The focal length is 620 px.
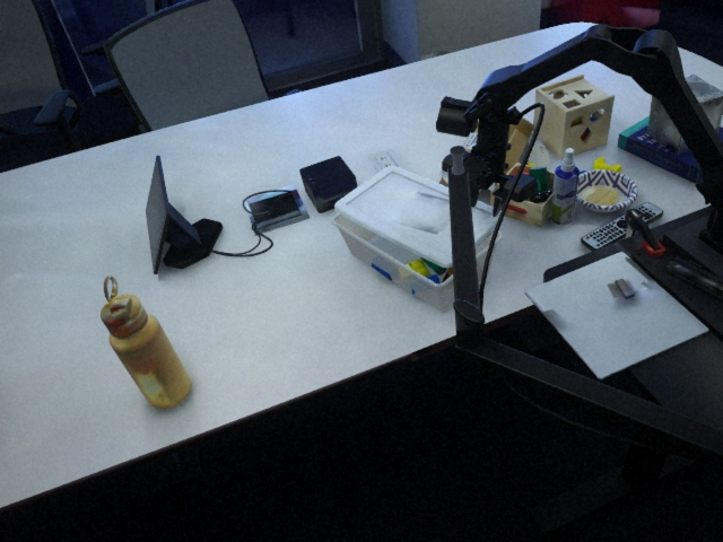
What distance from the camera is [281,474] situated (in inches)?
75.24

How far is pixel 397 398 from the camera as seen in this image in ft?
6.746

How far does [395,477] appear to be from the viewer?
6.093 feet

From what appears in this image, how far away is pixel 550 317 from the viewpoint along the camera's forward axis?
3.477 feet

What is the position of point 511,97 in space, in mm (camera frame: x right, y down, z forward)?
(252, -292, 1052)

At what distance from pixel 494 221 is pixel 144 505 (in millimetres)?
1380

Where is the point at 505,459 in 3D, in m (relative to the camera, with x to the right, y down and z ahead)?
(0.427, 0.558, 1.853)

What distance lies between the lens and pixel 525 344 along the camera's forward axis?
2129 millimetres

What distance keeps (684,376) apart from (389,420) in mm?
1168

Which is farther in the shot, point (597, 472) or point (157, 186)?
point (597, 472)

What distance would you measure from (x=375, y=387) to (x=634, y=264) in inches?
45.08

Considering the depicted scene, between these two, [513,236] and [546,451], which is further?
[546,451]

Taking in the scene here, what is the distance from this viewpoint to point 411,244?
127.7cm

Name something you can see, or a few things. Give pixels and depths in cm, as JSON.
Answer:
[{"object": "black tablet display", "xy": [184, 248], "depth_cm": 152.3}, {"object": "tan water bottle", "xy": [151, 376], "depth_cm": 114.1}, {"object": "wooden shape sorter cube", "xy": [559, 108], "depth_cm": 154.8}, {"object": "white square panel", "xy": [630, 322], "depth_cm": 103.0}, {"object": "white lid", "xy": [383, 200], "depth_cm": 140.6}]

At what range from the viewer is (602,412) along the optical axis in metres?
0.552

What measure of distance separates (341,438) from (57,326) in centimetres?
93.0

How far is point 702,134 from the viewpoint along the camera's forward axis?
965 mm

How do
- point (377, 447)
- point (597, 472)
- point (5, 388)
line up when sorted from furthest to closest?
point (377, 447), point (597, 472), point (5, 388)
